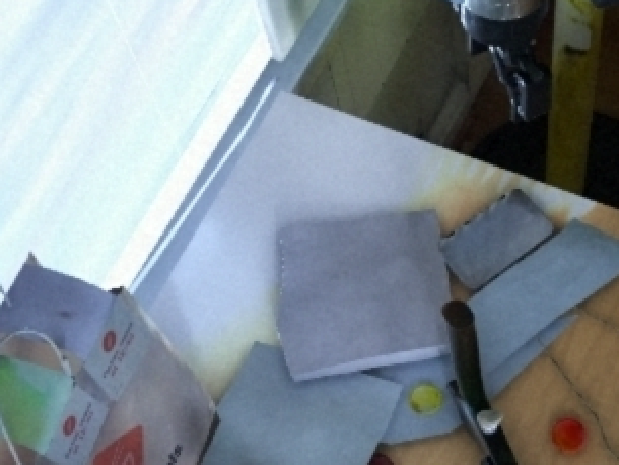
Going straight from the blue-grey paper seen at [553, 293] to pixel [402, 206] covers 19 centimeters.
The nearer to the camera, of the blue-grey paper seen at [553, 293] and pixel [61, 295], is pixel [61, 295].
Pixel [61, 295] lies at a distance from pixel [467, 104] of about 134 centimeters.
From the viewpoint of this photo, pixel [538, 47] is 234 centimeters away.
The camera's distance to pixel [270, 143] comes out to 144 centimeters.
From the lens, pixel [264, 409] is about 127 centimeters away.
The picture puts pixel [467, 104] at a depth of 227 centimeters.
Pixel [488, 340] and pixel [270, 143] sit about 33 centimeters from each other.
